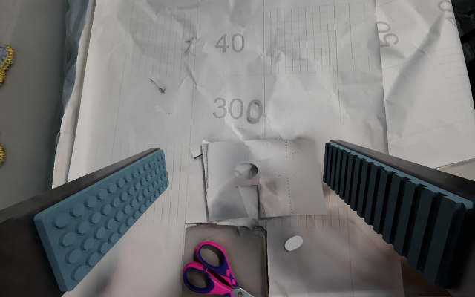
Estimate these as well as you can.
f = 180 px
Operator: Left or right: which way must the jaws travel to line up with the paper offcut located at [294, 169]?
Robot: right
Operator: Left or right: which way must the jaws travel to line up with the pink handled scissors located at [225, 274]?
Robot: left
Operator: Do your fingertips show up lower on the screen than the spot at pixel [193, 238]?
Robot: no
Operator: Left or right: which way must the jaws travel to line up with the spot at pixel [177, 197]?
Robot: left
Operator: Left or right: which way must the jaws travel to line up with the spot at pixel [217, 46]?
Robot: left
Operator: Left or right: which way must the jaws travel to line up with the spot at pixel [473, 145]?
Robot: right
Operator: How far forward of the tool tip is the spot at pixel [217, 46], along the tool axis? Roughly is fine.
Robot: 7 inches
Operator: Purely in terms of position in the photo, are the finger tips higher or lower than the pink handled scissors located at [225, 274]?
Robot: higher
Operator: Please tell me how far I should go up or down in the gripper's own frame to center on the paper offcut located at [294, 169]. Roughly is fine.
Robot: 2 inches down
